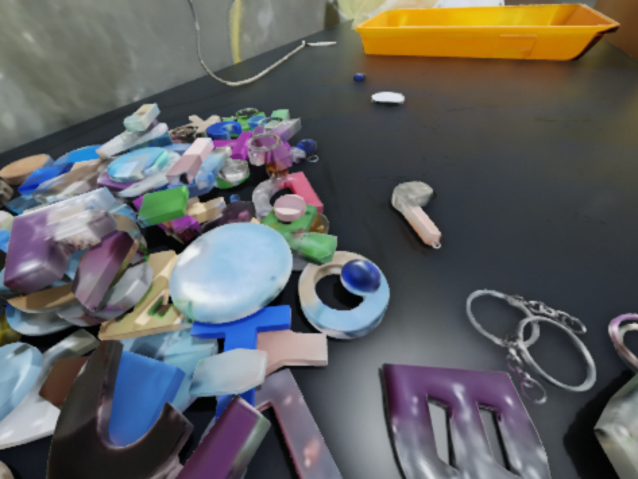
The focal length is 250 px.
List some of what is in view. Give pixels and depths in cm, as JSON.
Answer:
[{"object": "metal ring", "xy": [621, 333], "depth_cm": 11.6}]

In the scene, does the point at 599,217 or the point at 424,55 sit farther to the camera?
the point at 424,55

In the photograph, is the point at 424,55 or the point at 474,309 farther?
the point at 424,55

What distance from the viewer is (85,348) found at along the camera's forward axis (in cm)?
10.8

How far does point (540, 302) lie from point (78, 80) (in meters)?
0.481

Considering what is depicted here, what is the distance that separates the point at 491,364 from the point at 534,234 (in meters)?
0.091

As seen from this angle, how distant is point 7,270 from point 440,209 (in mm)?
216

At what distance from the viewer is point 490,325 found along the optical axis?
12.1cm

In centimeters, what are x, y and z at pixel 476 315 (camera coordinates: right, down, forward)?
(7.2, 3.4, 12.4)

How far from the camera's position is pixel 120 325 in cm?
10.7

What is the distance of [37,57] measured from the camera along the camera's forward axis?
245 millimetres

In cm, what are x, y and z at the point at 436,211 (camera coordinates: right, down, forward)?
(7.6, -2.0, 17.2)

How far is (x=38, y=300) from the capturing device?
9.7 cm

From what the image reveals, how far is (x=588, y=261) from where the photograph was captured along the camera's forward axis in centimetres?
14.5

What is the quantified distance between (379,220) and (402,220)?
14 mm

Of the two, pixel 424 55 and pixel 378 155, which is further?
pixel 424 55

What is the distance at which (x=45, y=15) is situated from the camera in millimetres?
239

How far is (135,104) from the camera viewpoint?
1.077 feet
